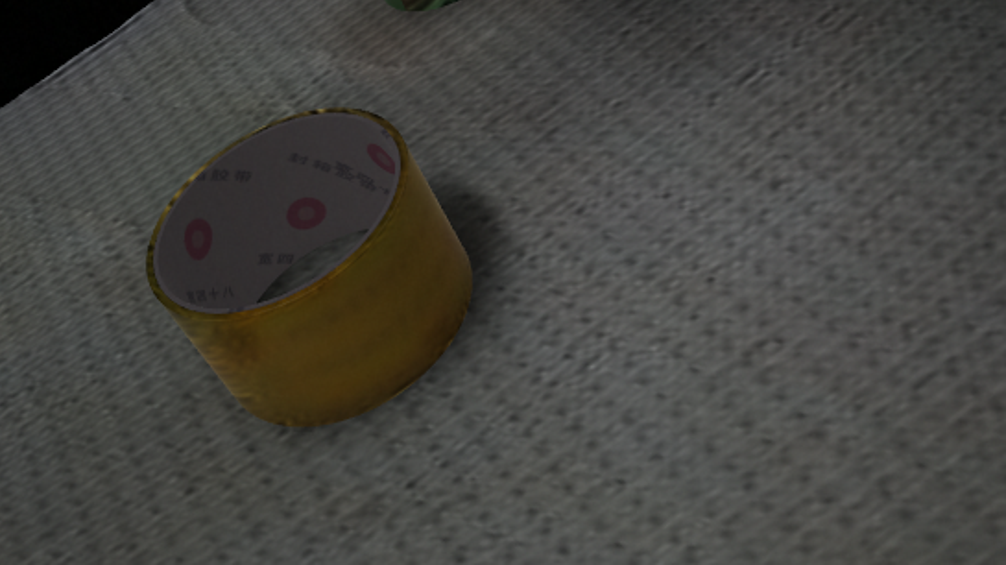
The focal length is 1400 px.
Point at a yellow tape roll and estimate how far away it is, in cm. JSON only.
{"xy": [301, 364], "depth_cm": 39.6}
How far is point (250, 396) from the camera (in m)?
0.416
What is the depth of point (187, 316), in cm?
39.4
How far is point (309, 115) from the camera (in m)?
0.440
